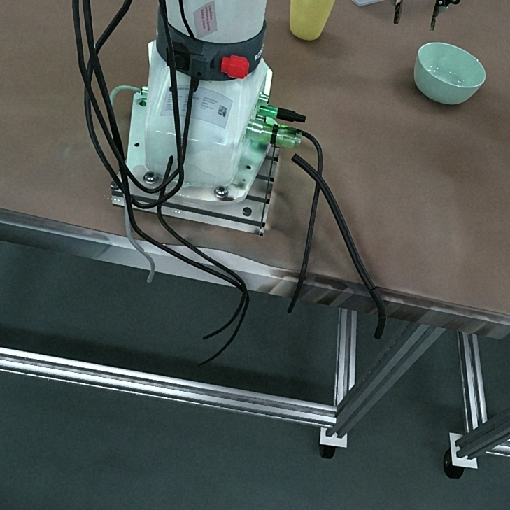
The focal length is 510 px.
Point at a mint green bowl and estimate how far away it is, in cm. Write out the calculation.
Pixel: (452, 70)
Endpoints: (414, 63), (480, 85)
Size in the image = √((480 − 414)² + (85 − 63)²) = 70 px
True size ≈ 11.1 cm
Distance = focal length × true size / size in the image = 510 × 11.1 / 70 = 80.9 cm
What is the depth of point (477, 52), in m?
0.98
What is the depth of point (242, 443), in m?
1.20
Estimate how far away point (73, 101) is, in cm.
67.1
